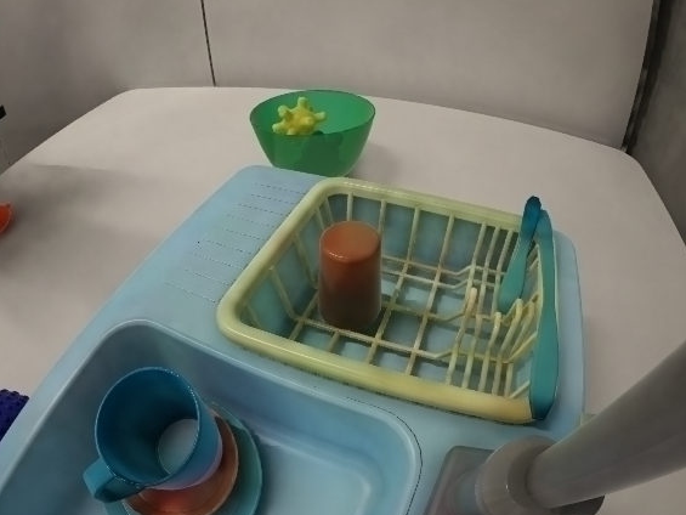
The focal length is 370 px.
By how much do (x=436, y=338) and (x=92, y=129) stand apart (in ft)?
2.617

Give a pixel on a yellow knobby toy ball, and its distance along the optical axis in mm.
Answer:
(296, 122), 438 mm

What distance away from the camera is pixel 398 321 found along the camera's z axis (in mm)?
247

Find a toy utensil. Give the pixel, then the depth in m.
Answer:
(543, 367), 0.149 m

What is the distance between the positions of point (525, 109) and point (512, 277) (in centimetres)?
53.2

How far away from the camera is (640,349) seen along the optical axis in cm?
27.0

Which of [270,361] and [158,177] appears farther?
[158,177]

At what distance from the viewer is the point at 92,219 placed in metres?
0.415

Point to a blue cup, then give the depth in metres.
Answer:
(137, 435), 0.156 metres

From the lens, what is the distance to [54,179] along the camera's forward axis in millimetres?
503

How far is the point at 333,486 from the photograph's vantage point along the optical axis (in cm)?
17.0

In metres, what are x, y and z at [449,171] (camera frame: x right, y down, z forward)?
(0.143, -0.114, 0.478)

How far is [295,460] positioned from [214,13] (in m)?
0.814

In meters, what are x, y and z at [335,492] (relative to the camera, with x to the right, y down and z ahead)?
(-0.003, 0.122, 0.167)

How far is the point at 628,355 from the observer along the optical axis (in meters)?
0.267

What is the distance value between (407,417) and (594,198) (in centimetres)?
46.6

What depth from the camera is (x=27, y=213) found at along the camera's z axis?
0.434 meters

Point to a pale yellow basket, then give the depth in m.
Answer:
(453, 395), 0.147 m

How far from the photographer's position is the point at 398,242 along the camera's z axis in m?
0.283

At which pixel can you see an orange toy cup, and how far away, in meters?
[346,298], 0.213 meters

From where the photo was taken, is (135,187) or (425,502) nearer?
(425,502)

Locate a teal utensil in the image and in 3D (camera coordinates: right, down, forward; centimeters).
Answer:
(508, 298), at (10.3, 2.6, 21.8)

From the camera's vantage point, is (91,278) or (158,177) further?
(158,177)
